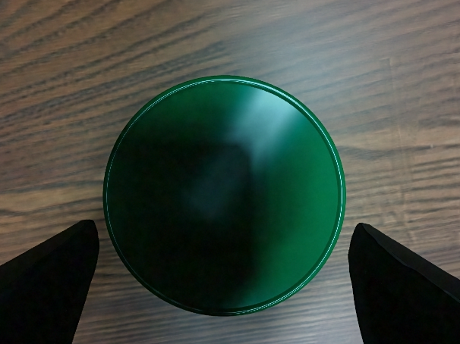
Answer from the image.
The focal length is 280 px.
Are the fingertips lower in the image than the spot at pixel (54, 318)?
No.
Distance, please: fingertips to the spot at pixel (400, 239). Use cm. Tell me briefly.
Estimated at 12.4 cm.
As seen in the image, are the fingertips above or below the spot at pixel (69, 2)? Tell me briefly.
The fingertips appear below the spot at pixel (69, 2) in the image.
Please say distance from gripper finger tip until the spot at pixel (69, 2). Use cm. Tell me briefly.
Approximately 15.1 cm.
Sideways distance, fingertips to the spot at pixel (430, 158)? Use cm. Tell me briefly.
Something like 11.9 cm right.
